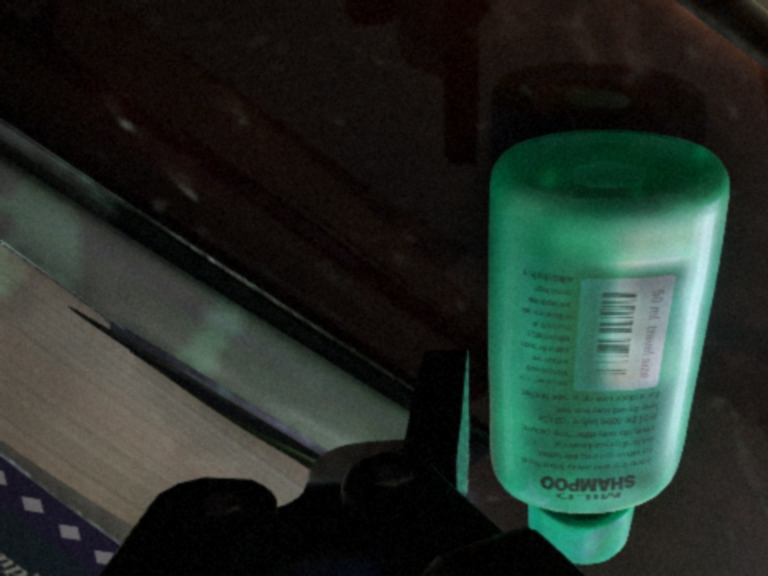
how far up or down should you move the gripper, in its own frame, to line up on the point at column 732, row 100, in centimetres? 4.6 cm up.
Would you say the green bottle at pixel column 560, row 367 is left or right of the gripper? Left.
Before grasping, in my camera's picture, do I need to go up or down to point straight at the point at column 495, row 36? Up.
lateral/vertical alignment correction for the point at column 660, row 362
Report lengths in centimetres. 0.1 cm to the left, then 0.0 cm up.
Which way to the point at column 495, row 36 from the tool tip, left or right? Left.
